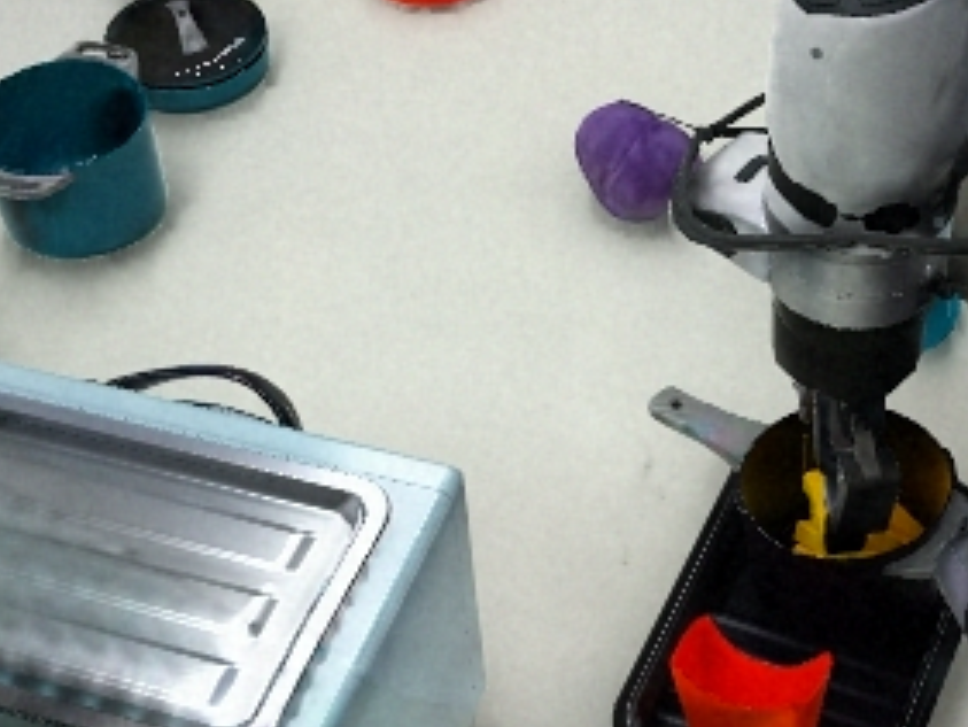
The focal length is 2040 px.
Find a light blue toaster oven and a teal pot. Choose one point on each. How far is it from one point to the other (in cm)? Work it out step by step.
Light blue toaster oven: pixel (418, 666), depth ~ 93.7 cm
Teal pot: pixel (39, 163), depth ~ 137.5 cm
Difference across the image ~ 41.5 cm
Depth difference = 137.5 - 93.7 = 43.8 cm
Total distance = sqrt(difference across the image**2 + depth difference**2) = sqrt(41.5**2 + 43.8**2) = 60.3 cm
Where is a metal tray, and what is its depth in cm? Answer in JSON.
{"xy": [194, 608], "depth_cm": 88.7}
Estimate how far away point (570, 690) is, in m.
1.09
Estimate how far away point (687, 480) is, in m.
1.19
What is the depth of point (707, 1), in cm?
150.1
